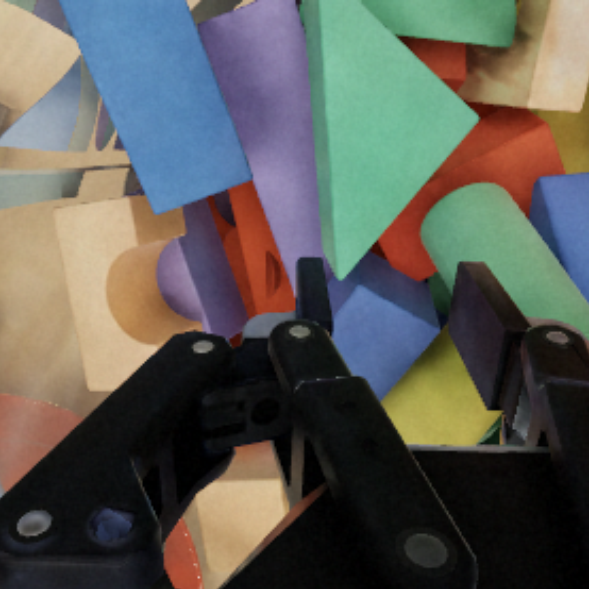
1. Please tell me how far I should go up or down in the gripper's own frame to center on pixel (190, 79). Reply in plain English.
It's 0.044 meters up in the gripper's frame.
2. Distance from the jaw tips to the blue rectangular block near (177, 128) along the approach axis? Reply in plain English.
That'd be 0.058 meters.
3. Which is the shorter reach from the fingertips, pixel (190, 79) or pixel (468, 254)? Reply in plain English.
Go with pixel (468, 254).
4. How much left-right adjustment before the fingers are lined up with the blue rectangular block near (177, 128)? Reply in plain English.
0.061 meters left.
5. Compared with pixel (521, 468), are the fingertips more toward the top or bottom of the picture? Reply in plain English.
The fingertips are nearer the top of the picture than pixel (521, 468).
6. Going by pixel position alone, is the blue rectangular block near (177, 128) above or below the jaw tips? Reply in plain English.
In the image, the blue rectangular block near (177, 128) is above the jaw tips.
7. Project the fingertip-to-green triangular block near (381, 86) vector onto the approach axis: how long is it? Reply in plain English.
Around 0.067 meters forward.
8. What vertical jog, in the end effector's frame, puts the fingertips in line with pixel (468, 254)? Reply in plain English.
Go 0.013 meters down.
